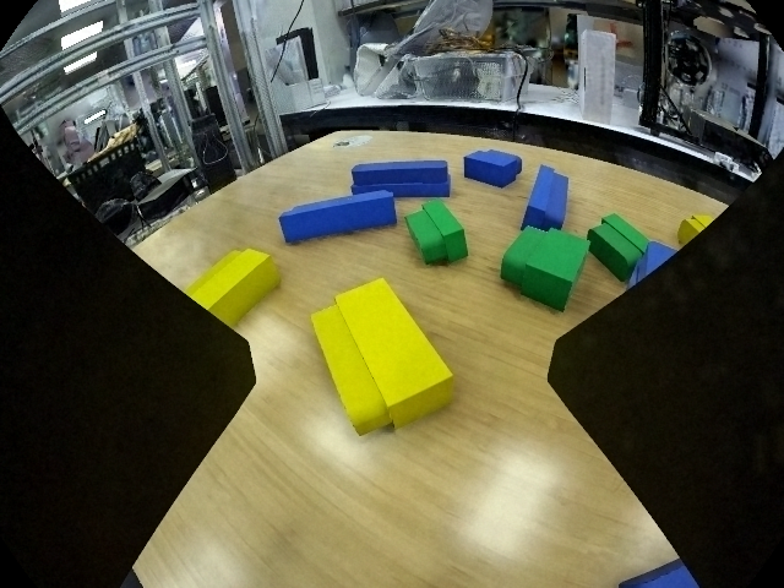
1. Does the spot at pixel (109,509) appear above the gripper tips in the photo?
No.
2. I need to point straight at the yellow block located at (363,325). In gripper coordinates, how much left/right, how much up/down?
Left 0.021 meters, then down 0.041 meters.
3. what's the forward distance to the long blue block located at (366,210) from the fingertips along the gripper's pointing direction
Roughly 0.277 meters.
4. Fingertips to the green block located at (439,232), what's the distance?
Roughly 0.211 meters.
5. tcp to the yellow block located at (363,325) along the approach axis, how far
Roughly 0.119 meters.
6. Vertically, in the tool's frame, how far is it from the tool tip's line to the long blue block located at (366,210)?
Up 0.023 meters.
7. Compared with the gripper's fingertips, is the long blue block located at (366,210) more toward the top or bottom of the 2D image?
Top.
